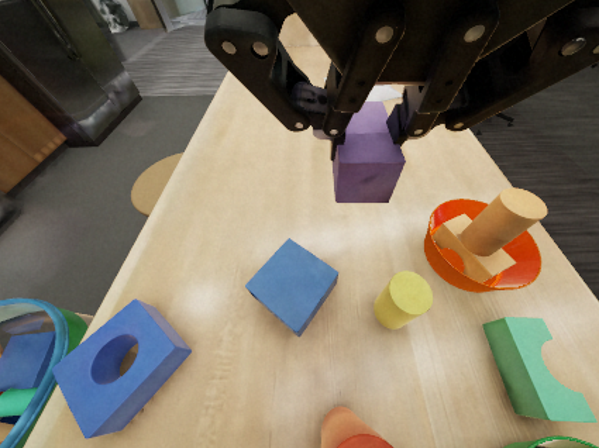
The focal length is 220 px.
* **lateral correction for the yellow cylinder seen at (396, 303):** Right.
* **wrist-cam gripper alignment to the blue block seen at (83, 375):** 23.6 cm left; 17.8 cm down.
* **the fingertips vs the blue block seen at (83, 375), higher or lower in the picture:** Higher.
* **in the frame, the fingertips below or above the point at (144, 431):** Above.
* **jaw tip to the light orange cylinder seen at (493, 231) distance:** 17.3 cm.
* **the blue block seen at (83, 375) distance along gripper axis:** 7.4 cm.
